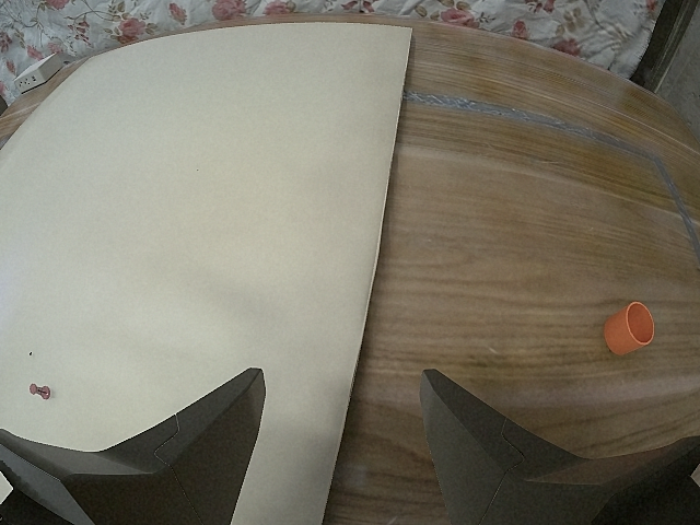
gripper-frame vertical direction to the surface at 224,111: up
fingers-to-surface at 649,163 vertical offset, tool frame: 4.3 inches up
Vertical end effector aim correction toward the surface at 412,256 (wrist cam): up
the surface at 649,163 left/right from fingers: 13.9 inches to the right
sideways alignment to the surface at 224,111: 4.3 inches to the left
